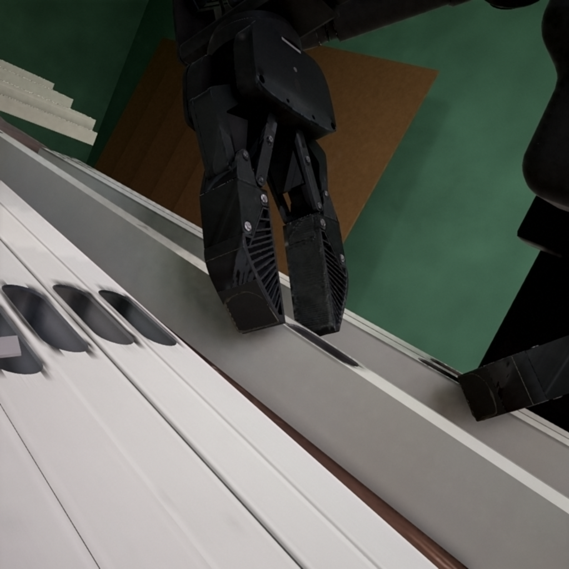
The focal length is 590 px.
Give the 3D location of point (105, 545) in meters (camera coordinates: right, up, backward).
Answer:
(-0.028, -0.042, -0.093)

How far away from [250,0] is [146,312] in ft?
0.692

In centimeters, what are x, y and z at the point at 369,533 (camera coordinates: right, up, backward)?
(1.9, -5.6, -13.3)

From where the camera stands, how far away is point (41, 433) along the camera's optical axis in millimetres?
115

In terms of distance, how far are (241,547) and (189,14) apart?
1.190 feet

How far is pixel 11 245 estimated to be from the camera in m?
0.221

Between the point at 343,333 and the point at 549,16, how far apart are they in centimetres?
41.4

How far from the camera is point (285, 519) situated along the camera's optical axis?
0.405 feet

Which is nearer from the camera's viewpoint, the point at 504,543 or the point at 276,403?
the point at 504,543

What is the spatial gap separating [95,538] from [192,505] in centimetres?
2.4

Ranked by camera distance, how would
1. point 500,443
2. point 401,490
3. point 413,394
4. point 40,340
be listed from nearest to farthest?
point 40,340 → point 401,490 → point 500,443 → point 413,394

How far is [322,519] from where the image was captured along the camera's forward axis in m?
0.130

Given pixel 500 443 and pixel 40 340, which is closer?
pixel 40 340

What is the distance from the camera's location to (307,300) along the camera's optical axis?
329 mm

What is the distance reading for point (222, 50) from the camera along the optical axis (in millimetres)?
331

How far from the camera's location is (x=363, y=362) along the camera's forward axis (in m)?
0.371

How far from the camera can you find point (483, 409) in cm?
30.9
